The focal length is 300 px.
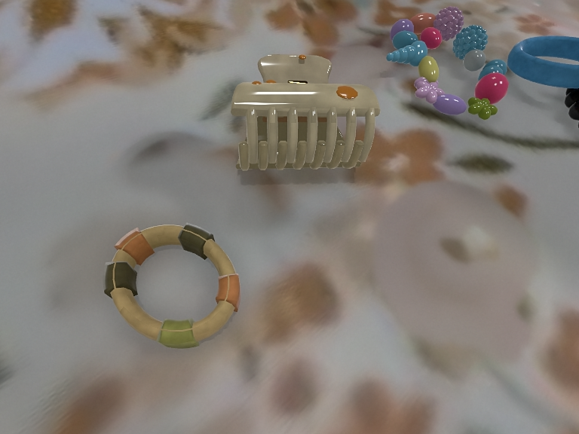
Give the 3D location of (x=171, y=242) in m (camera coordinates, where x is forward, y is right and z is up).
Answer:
(0.077, -0.030, -0.007)

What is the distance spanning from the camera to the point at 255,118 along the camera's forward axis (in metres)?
0.076

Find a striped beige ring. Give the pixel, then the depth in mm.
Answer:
[114,273], 66 mm

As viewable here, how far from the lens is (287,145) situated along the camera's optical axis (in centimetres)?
8.0

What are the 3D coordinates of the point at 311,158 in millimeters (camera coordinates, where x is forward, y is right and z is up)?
(84, 6, 16)

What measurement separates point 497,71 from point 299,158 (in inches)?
3.98

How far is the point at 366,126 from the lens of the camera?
0.081 meters

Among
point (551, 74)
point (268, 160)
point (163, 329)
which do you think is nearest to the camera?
point (163, 329)

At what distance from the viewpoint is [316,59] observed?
9.5 centimetres

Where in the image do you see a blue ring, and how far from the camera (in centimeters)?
[527, 65], 12.9 centimeters

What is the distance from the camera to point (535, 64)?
0.413ft

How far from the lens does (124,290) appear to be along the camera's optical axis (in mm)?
66

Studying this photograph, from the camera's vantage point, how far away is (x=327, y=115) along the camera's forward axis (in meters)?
0.079

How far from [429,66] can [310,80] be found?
5.8 cm

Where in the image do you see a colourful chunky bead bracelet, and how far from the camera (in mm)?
(476,38), 132 mm

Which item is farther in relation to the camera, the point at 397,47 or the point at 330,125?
the point at 397,47

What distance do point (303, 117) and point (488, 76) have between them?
0.081 m

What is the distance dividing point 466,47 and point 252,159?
0.118 metres

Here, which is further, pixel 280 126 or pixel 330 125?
pixel 280 126

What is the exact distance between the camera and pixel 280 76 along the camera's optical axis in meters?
0.093
